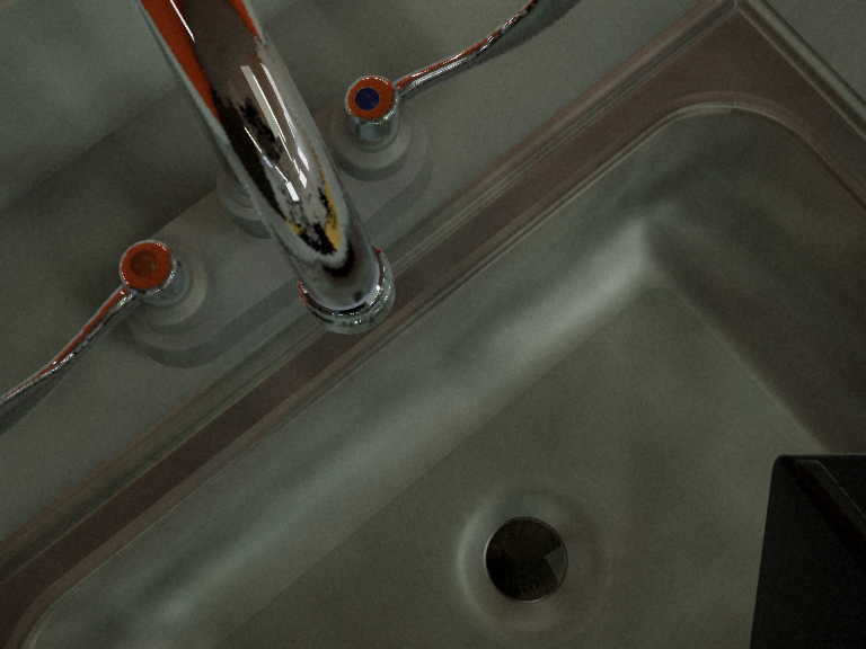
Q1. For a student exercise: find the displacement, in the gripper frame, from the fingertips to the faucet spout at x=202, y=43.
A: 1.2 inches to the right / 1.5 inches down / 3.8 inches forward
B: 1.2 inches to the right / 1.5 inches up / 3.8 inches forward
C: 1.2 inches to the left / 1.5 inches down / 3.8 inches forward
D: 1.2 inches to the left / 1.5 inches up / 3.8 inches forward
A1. D

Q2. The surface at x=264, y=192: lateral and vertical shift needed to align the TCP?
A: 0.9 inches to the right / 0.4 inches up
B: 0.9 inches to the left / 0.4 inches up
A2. B

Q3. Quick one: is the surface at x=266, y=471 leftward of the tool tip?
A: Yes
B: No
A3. A

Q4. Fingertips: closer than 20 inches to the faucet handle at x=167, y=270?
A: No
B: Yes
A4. B

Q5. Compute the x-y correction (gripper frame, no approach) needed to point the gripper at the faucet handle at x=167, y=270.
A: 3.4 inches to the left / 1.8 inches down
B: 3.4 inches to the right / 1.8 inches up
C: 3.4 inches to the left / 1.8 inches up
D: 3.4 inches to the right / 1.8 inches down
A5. A

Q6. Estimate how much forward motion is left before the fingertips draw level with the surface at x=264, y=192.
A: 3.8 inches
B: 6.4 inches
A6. A

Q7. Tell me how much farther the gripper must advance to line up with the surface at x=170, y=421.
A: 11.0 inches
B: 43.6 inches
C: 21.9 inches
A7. A

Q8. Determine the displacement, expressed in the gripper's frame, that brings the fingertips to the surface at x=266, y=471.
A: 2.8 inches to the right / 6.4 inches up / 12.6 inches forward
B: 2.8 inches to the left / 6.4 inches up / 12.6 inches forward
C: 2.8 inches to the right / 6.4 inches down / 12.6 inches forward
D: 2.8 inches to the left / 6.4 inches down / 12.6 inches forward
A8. D

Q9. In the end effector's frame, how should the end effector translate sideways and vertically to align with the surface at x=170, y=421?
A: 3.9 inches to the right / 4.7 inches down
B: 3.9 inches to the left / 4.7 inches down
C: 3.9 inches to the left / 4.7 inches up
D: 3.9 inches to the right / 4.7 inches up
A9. B

